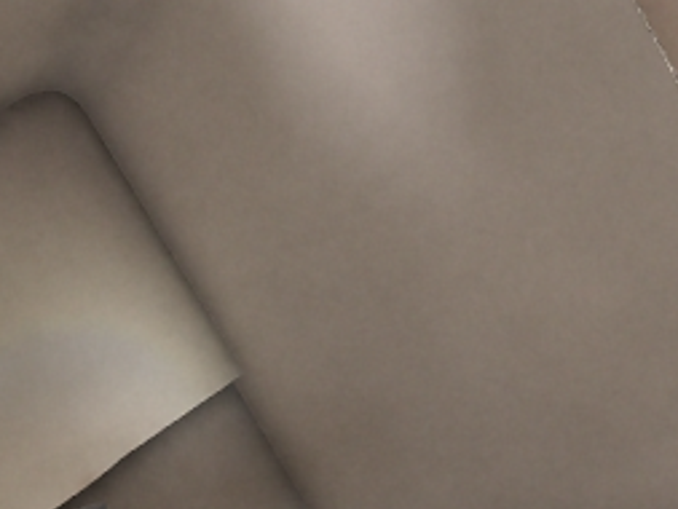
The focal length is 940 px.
greater camera distance (the spot at (293, 33), the spot at (164, 451)): The spot at (164, 451)
greater camera distance (the spot at (451, 271), the spot at (194, 467)): The spot at (194, 467)
greater camera distance (the spot at (6, 108), the spot at (317, 170)): The spot at (6, 108)
the spot at (12, 486) depth from viewpoint: 29.9 centimetres
the spot at (12, 486) to the spot at (451, 271) straight line: 15.4 centimetres
